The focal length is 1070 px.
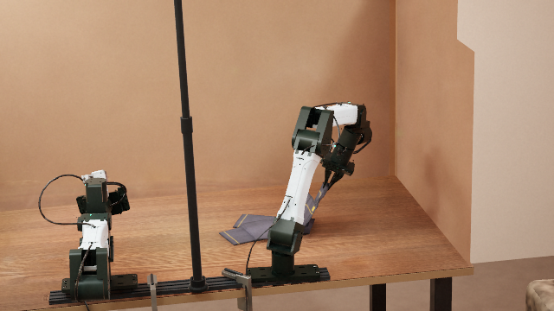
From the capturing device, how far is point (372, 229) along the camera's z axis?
3.230 metres

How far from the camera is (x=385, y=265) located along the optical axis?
117.49 inches

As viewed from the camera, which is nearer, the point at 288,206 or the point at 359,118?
the point at 288,206

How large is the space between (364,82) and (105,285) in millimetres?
1331

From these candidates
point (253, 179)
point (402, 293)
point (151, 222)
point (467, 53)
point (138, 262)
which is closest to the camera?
point (467, 53)

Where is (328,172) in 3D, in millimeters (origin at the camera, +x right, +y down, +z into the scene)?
(152, 50, 3159)

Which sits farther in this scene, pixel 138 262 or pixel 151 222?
pixel 151 222

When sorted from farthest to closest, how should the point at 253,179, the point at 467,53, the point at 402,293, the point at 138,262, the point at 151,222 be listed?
the point at 402,293, the point at 253,179, the point at 151,222, the point at 138,262, the point at 467,53

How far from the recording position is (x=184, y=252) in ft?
10.213

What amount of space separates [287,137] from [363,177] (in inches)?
12.16

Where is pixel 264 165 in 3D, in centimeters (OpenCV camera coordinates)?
(-4.2, 3.3, 357.7)

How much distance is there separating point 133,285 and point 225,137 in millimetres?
827

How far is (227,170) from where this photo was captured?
3560mm

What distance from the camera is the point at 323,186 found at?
3.200m

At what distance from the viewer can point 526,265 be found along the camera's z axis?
15.317 ft

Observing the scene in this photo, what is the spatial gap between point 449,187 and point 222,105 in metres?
0.827

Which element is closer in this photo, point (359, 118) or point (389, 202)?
point (359, 118)

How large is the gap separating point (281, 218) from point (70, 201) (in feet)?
3.044

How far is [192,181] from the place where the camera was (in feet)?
9.032

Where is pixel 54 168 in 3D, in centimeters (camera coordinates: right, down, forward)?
(-72.1, 4.3, 345.4)

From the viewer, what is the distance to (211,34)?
340.3cm

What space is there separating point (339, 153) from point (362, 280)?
41.5cm

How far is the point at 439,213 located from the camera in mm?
3204
